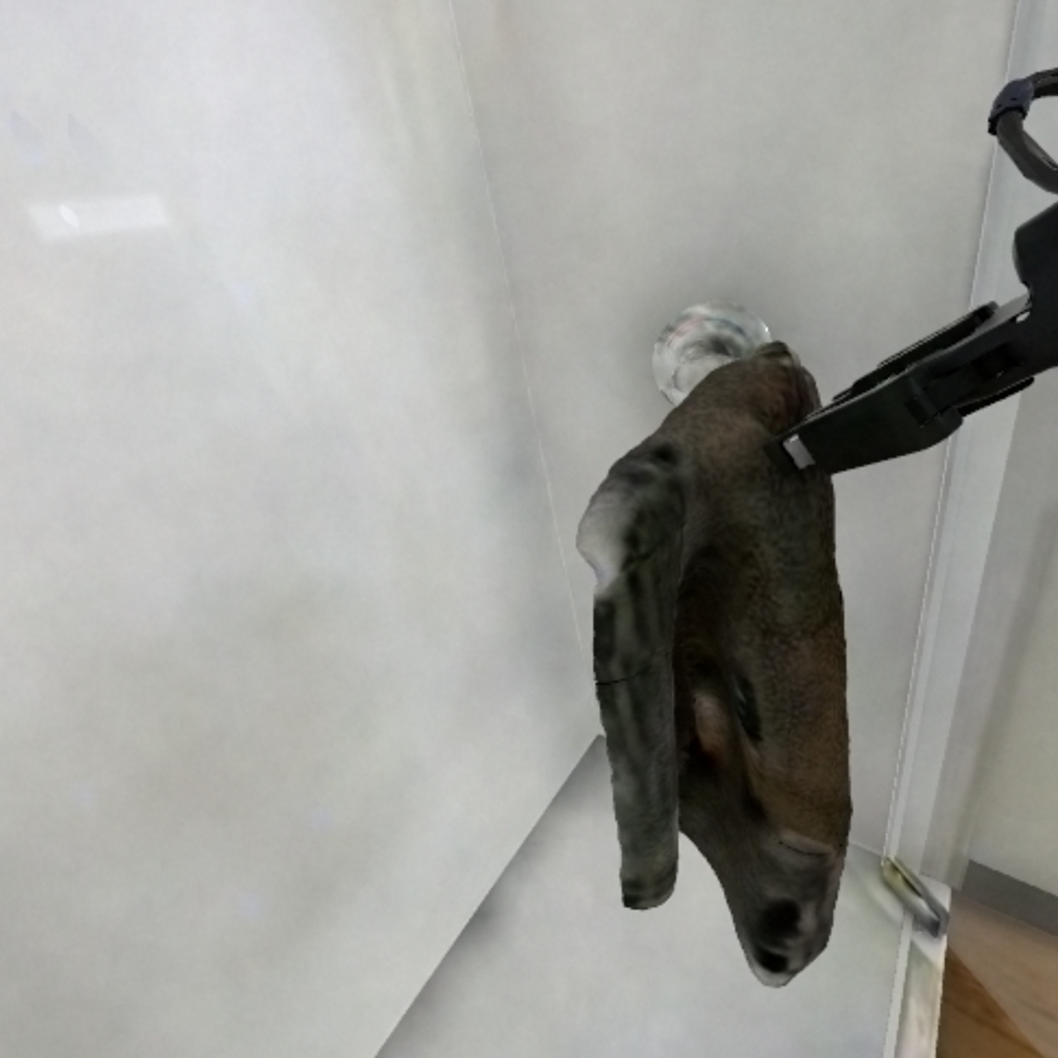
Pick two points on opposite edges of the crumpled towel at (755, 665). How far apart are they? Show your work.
True size ≈ 14.5 cm
Endpoints: (593, 679), (846, 658)
Size in pixels = √((846 − 593)² + (679 − 658)²) = 254 px
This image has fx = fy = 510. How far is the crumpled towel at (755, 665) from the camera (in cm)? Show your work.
Distance from the camera = focal length × true size ÷ size in pixels = 510 × 14.5 ÷ 254 = 29.1 cm
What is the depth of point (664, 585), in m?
0.27
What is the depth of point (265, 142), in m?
0.62
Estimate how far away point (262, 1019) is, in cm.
77.8
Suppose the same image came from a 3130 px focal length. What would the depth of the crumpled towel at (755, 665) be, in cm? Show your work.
Distance from the camera = focal length × true size ÷ size in pixels = 3130 × 14.5 ÷ 254 = 178.7 cm
